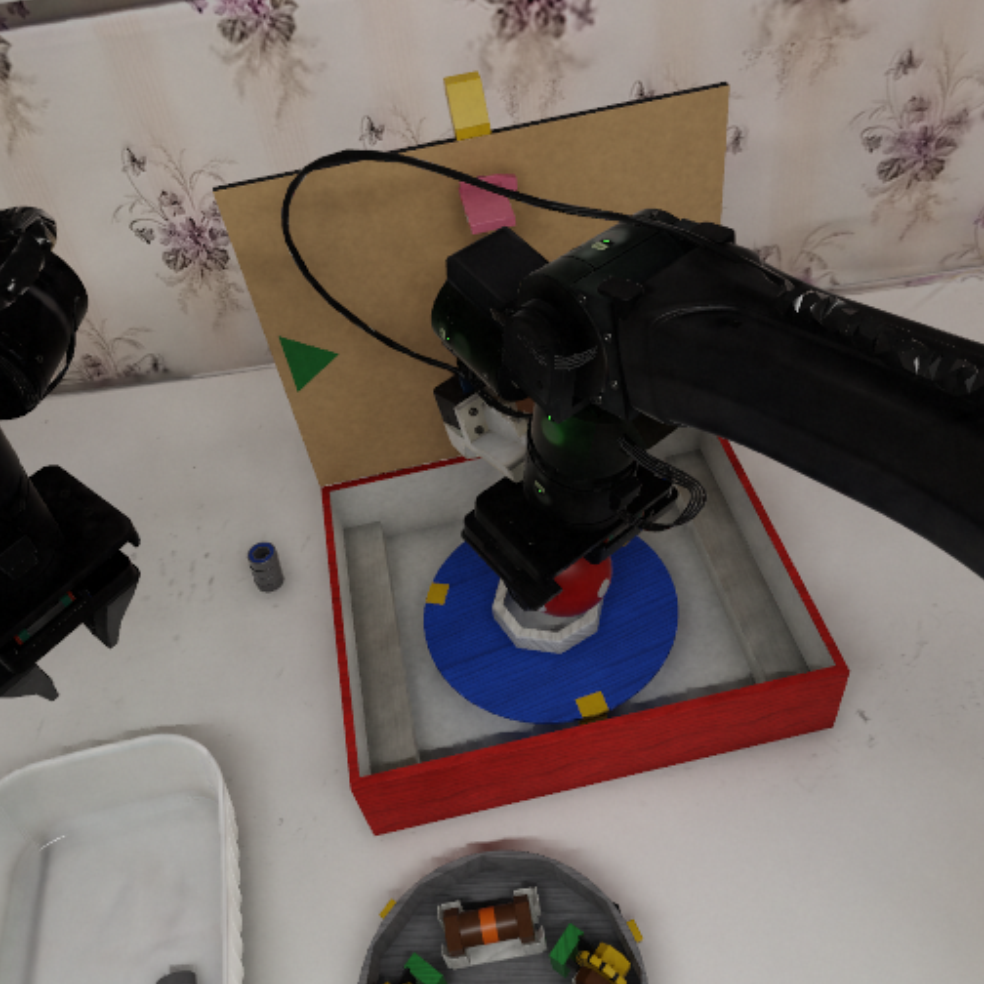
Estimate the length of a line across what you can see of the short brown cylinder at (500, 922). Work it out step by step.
True size ≈ 4.7 cm
Edge pixels: (445, 933), (531, 917)
Size in the image = √((531 − 445)² + (933 − 917)²) = 87 px
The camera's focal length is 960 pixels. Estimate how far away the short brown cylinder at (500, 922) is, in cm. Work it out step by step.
Distance from the camera = focal length × true size / size in the image = 960 × 4.7 / 87 = 51.9 cm
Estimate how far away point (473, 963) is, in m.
0.526
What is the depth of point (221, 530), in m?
0.793
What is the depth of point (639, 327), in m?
0.369
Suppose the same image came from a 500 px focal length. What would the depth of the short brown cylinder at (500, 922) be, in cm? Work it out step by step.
Distance from the camera = focal length × true size / size in the image = 500 × 4.7 / 87 = 27.0 cm
